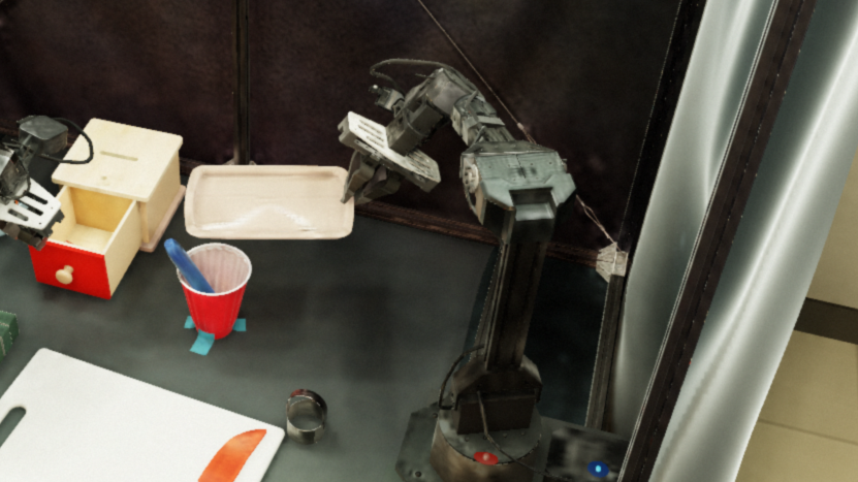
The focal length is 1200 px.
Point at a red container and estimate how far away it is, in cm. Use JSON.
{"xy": [208, 320], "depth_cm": 161.8}
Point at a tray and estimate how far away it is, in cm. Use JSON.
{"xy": [233, 199], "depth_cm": 161.4}
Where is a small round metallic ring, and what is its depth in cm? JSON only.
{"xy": [306, 405], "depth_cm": 155.8}
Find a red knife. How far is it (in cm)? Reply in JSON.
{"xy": [233, 449], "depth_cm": 150.8}
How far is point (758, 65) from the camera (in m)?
0.688
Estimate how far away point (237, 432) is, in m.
1.530
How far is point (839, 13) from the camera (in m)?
0.699
